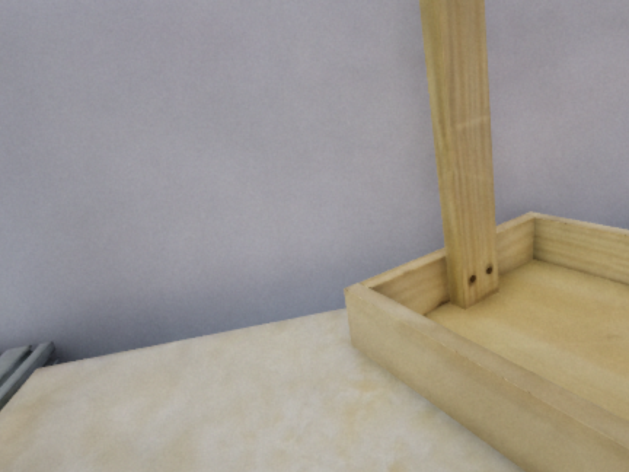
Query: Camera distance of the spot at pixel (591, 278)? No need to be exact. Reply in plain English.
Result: Relative to the camera, the spot at pixel (591, 278) sits at a depth of 37 centimetres.
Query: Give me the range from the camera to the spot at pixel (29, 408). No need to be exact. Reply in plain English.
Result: From the lens, the spot at pixel (29, 408) is about 34 centimetres away.
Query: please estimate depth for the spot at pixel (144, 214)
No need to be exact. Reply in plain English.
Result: From the viewpoint of this photo, the spot at pixel (144, 214) is 42 centimetres away.
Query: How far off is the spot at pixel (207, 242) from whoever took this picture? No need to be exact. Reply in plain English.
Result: Relative to the camera, the spot at pixel (207, 242) sits at a depth of 43 centimetres.
